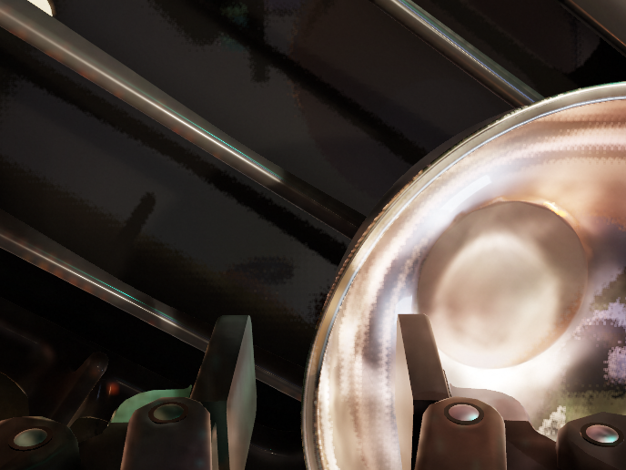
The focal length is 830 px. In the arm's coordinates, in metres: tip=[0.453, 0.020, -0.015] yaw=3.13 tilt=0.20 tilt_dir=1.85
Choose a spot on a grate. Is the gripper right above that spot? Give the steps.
Grate: pixel (52, 39)
Spot straight below the gripper: (322, 329)
Gap right in the image ≈ -0.057 m
Gap up in the image ≈ 0.051 m
Image right, in the arm's axes = (cos(yaw), sin(yaw)) = (cos(3.13), sin(3.13)) = (-1.000, 0.012)
Image up, in the arm's axes = (-sin(yaw), cos(yaw)) = (-0.012, -1.000)
Move = gap right × image right + gap up × image up = -0.057 × (-1.000, 0.012) + 0.051 × (-0.012, -1.000) = (0.056, -0.052) m
Target = tip + move = (0.453, 0.020) + (0.056, -0.052) = (0.509, -0.032) m
Distance to move = √(0.056² + (-0.052)²) = 0.076 m
Lined up (within 0.02 m)? 0.076 ≥ 0.02, so no
